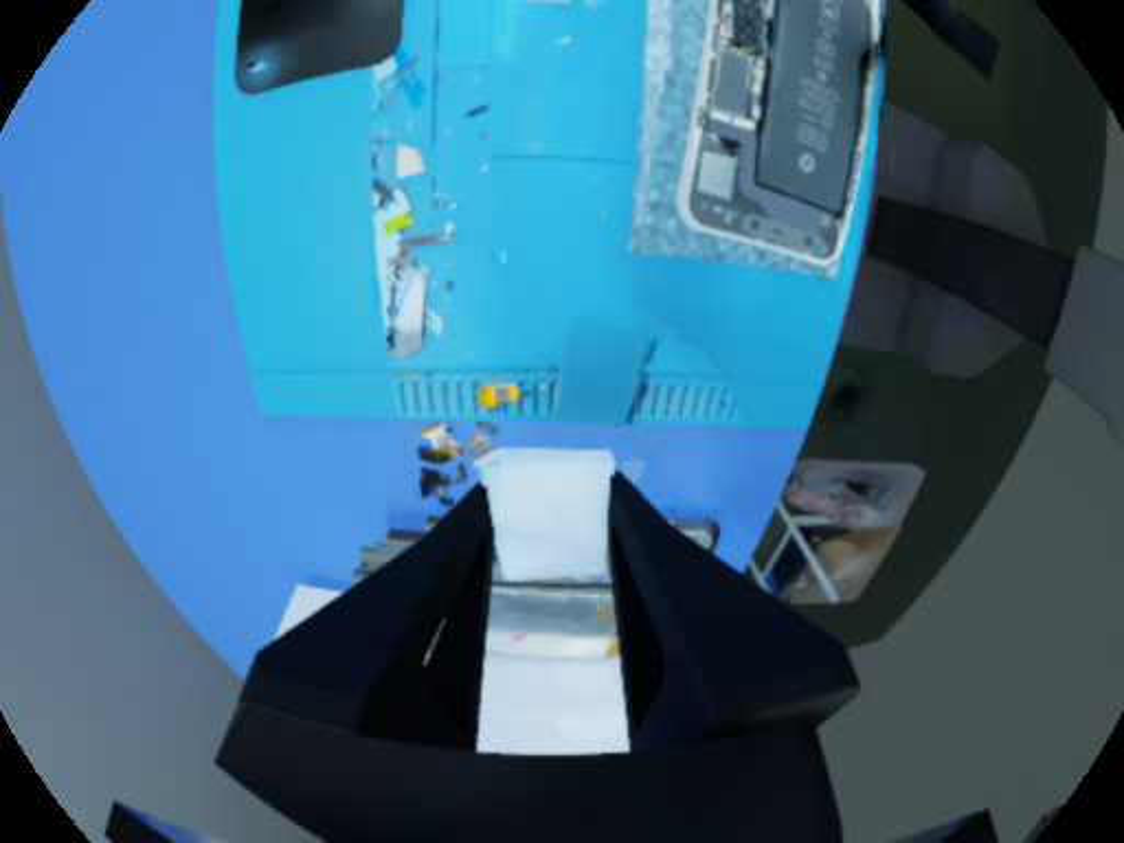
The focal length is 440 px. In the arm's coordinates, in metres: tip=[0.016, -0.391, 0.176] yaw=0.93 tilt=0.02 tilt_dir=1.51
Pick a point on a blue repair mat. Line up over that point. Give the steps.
Blue repair mat: pixel (670, 356)
Where the gripper would land: (549, 366)
Gap right in the image ≈ 0.051 m
Gap up in the image ≈ 0.005 m
Image right, in the arm's axes = (cos(yaw), sin(yaw)) = (cos(0.93), sin(0.93)) = (0.598, 0.802)
Image up, in the arm's axes = (-sin(yaw), cos(yaw)) = (-0.802, 0.598)
Move = gap right * image right + gap up * image up = 0.051 * (0.598, 0.802) + 0.005 * (-0.802, 0.598) = (0.026, 0.044) m
Target = tip + move = (0.016, -0.391) + (0.026, 0.044) = (0.042, -0.347) m
Length of the move = sqrt(0.026^2 + 0.044^2) = 0.051 m
Already lined up (within 0.02 m)? 0.051 >= 0.02, so no
